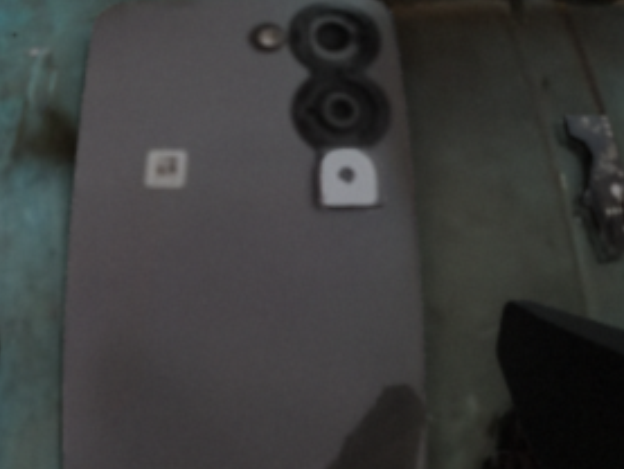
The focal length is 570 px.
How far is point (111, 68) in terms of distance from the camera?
4.77 inches

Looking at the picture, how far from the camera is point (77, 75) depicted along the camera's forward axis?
12.4 cm

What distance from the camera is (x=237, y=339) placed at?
0.360 feet

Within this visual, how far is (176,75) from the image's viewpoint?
4.80 inches

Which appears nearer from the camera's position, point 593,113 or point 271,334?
point 271,334

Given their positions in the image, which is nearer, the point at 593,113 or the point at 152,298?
the point at 152,298

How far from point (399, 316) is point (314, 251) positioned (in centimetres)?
2.2

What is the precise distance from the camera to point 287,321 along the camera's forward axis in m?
0.11

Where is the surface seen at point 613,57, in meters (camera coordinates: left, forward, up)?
(-0.084, 0.137, 0.047)

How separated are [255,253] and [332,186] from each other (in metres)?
0.02

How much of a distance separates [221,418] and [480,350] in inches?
2.17

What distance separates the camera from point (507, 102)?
130mm

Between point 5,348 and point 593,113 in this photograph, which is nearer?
point 5,348

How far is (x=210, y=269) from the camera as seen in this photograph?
0.369 feet

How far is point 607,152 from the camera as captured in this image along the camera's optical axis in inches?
4.97

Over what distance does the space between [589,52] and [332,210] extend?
0.280ft

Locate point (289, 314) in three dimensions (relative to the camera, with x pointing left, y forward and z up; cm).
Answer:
(0.4, 11.1, -1.6)

